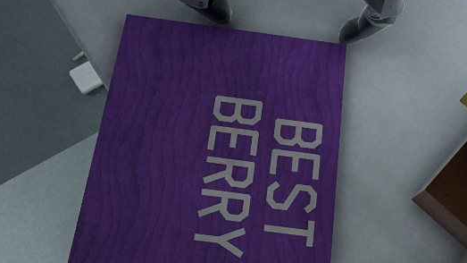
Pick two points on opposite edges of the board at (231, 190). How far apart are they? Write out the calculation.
Physical size ≈ 11.2 cm
Opposite edges: (89, 171), (334, 205)
Size in pixels = √((334 - 89)² + (205 - 171)²) = 247 px
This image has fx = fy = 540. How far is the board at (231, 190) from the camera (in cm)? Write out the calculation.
Depth = focal length · physical size / size in pixels = 540 · 11.2 / 247 = 24.5 cm
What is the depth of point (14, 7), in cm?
104.6
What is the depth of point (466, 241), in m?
0.245
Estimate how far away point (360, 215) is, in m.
0.252
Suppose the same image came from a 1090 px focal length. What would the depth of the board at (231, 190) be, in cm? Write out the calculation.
Depth = focal length · physical size / size in pixels = 1090 · 11.2 / 247 = 49.4 cm
